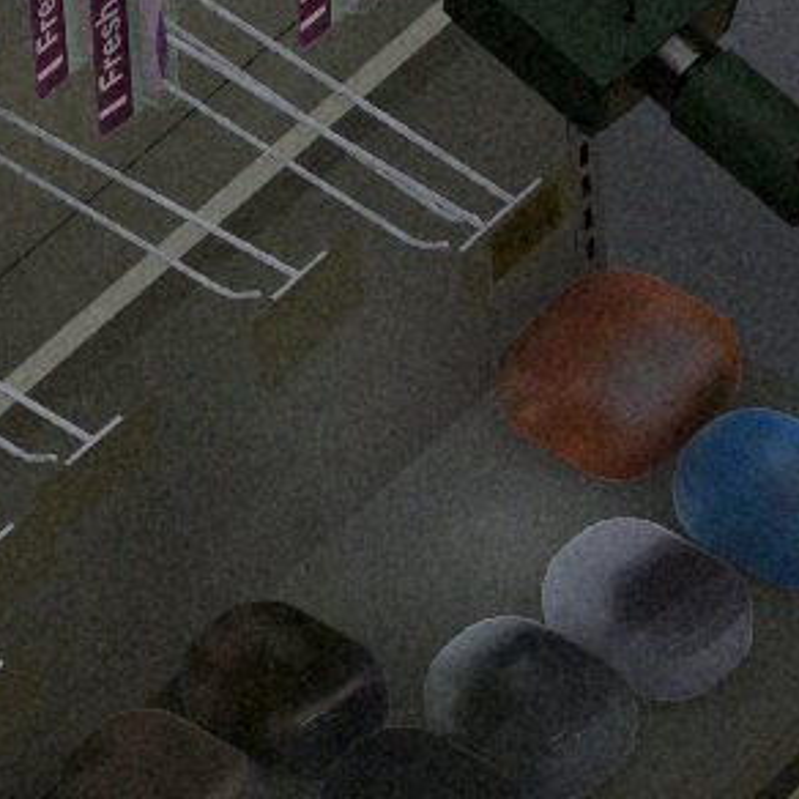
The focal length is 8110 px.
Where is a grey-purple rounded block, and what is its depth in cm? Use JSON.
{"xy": [644, 589], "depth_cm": 441.1}
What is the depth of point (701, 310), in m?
4.559
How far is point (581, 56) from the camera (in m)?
3.581
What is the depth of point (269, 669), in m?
4.402
